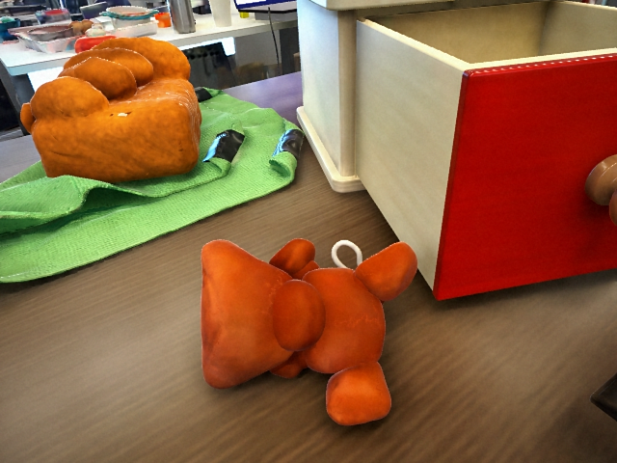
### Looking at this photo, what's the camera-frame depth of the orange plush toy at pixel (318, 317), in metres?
0.136

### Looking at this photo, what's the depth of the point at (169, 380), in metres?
0.154

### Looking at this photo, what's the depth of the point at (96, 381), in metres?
0.155

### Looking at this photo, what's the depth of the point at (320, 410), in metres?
0.140

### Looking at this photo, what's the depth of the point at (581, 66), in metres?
0.123

